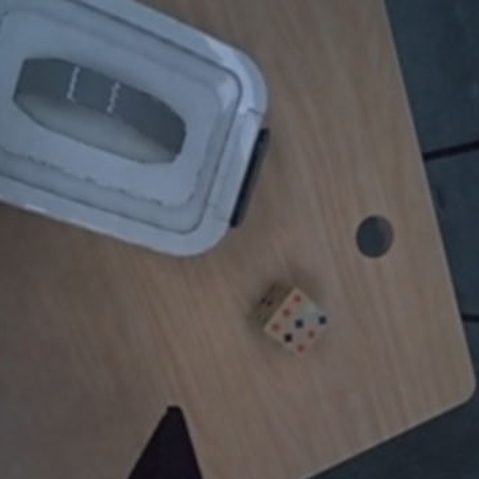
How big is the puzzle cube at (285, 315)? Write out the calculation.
Physical span ≈ 7.4 cm
Endpoints: (263, 297), (316, 339)
Span in pixels = sqrt((316 - 263)^2 + (339 - 297)^2) = 68 px
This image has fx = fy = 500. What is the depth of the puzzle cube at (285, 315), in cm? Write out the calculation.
Depth = focal length * physical span / span in pixels = 500 * 7.4 / 68 = 54.4 cm
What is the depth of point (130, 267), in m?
0.526
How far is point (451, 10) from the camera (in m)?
1.225
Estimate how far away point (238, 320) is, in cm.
56.3
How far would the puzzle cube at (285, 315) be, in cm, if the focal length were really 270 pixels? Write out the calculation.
Depth = focal length * physical span / span in pixels = 270 * 7.4 / 68 = 29.4 cm
